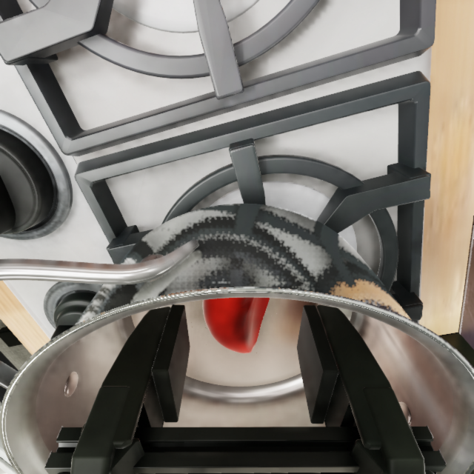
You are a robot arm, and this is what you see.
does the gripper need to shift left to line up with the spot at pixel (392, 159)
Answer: no
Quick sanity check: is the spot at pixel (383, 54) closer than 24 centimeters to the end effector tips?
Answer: yes
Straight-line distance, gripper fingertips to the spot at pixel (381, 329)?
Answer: 5.7 centimeters
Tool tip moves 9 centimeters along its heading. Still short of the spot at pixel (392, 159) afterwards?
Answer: no
